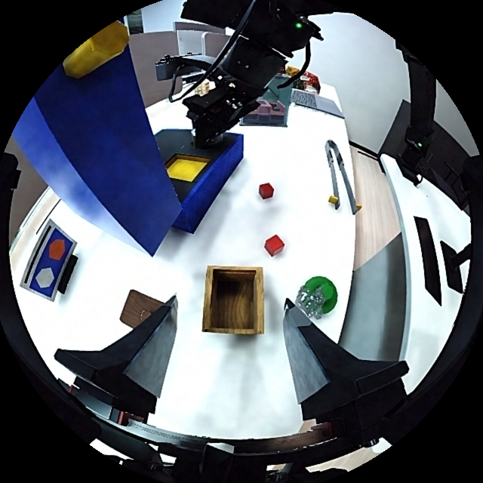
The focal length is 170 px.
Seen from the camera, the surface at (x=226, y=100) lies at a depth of thirteen centimetres.
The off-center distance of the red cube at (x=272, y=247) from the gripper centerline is four centimetres to the right.
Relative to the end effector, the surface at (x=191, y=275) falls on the left.
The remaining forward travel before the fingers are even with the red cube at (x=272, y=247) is seven centimetres.
